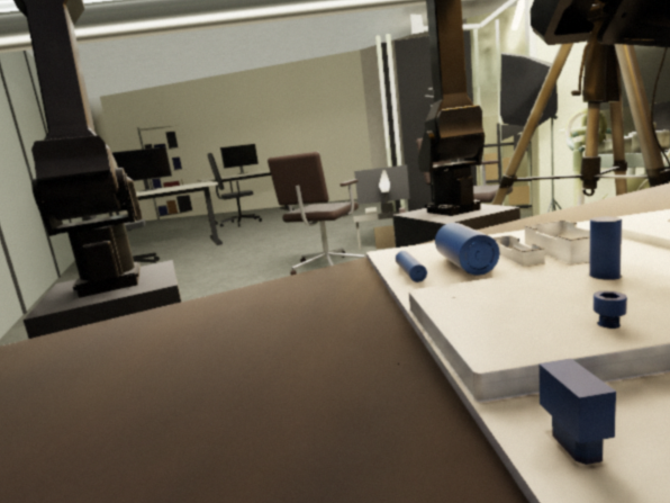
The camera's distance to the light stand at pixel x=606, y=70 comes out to 0.80 m.
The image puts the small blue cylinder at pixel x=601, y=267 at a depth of 0.24 m.
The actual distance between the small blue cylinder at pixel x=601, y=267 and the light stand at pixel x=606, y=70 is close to 0.77 m.
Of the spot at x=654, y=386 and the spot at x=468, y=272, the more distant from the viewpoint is the spot at x=468, y=272.
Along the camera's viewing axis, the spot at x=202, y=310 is 0.34 m out.
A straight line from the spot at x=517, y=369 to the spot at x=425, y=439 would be 0.05 m long.
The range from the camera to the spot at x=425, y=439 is 0.16 m.
